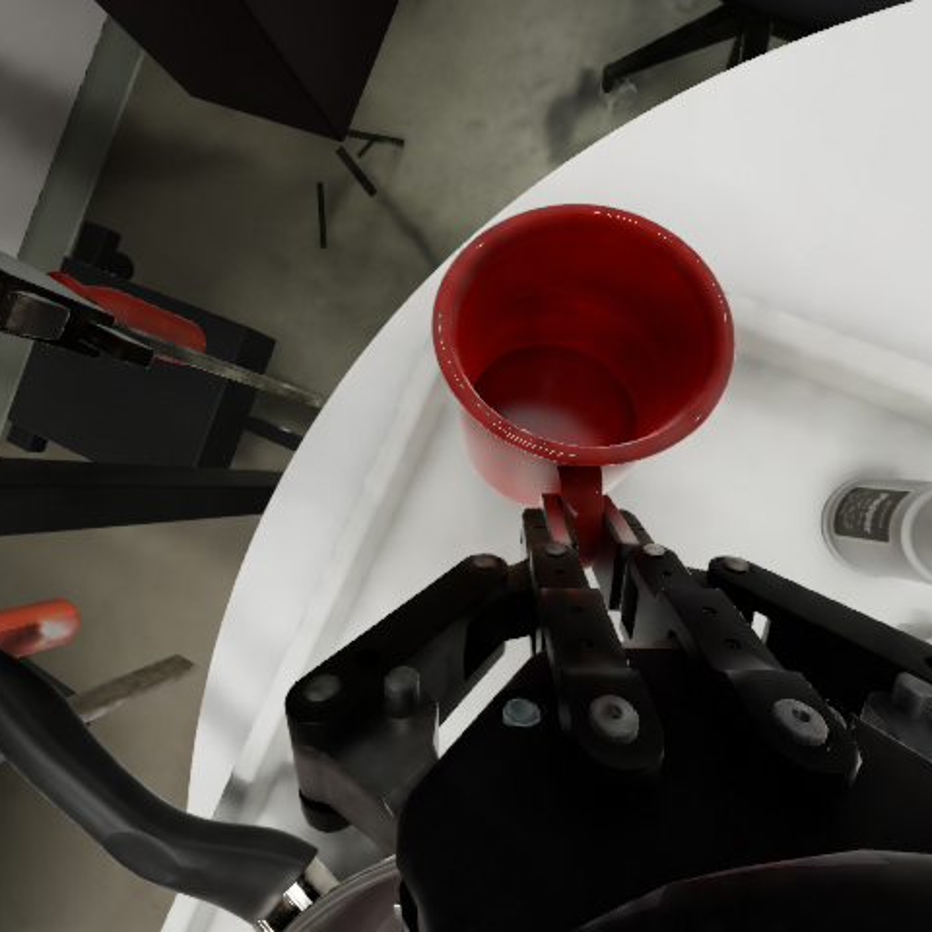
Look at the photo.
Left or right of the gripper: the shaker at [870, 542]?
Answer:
right
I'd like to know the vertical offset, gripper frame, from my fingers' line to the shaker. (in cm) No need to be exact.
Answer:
down 2
